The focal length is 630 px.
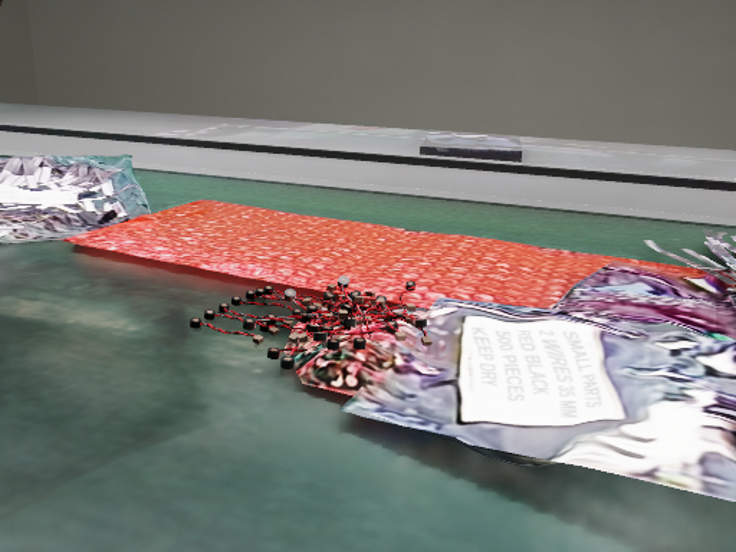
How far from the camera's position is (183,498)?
0.522 feet

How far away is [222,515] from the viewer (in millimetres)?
153

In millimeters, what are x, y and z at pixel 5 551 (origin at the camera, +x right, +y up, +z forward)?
(-81, -61, 140)

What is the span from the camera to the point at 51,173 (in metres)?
0.536

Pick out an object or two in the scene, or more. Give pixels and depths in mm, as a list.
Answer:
- silver bag (567, 411): 193 mm

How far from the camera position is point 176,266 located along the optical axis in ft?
1.126

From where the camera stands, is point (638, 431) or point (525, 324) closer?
point (638, 431)

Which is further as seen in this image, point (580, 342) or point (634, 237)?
point (634, 237)

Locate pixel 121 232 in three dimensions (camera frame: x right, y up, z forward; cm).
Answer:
(-15.2, 2.7, 38.7)

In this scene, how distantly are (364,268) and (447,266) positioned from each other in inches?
1.80

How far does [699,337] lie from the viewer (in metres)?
0.221

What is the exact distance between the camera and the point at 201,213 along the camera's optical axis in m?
0.444

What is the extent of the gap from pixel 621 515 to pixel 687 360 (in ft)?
0.237

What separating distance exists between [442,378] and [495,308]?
4.9 cm

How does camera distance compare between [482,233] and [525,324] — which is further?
[482,233]

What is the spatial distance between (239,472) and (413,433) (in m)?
0.054

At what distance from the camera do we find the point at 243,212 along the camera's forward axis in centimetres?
45.4

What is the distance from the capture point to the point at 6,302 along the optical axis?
28.3cm
